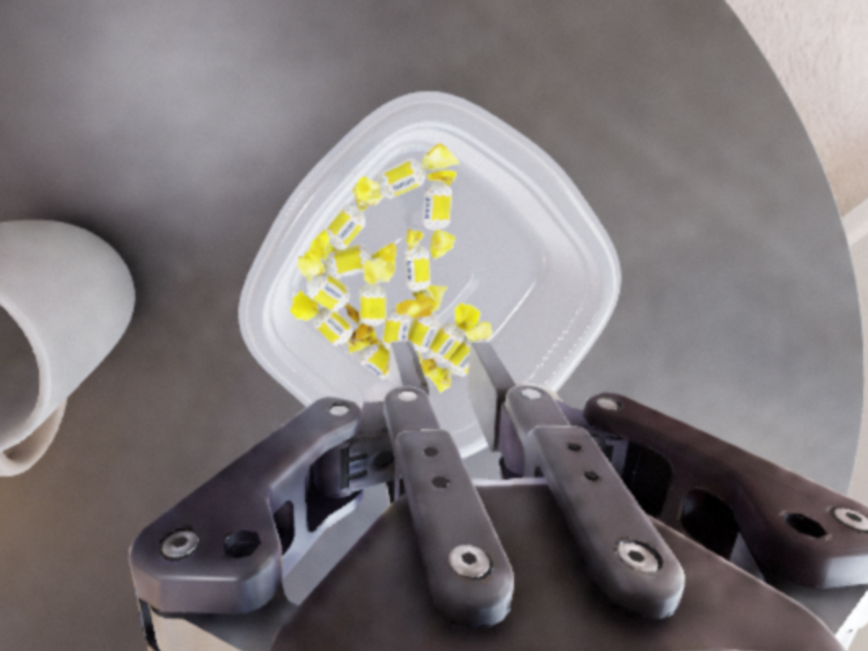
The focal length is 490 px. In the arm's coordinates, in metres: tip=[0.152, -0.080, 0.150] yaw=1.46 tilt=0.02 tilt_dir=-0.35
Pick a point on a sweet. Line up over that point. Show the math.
Sweet: pixel (431, 219)
Where the gripper would land: (409, 273)
Offset right in the picture ≈ 0.011 m
Offset up in the picture ≈ 0.031 m
Picture right, in the arm's axes = (cos(yaw), sin(yaw)) = (cos(1.46), sin(1.46)) = (0.111, 0.994)
Picture up, in the arm's axes = (-sin(yaw), cos(yaw)) = (-0.994, 0.111)
Move = offset right * picture right + offset up * picture up = 0.011 * (0.111, 0.994) + 0.031 * (-0.994, 0.111) = (-0.030, 0.014) m
Target = tip + move = (0.152, -0.080) + (-0.030, 0.014) = (0.122, -0.066) m
Length of the move = sqrt((-0.030)^2 + 0.014^2) = 0.033 m
Lined up already (within 0.02 m)? 0.033 >= 0.02, so no
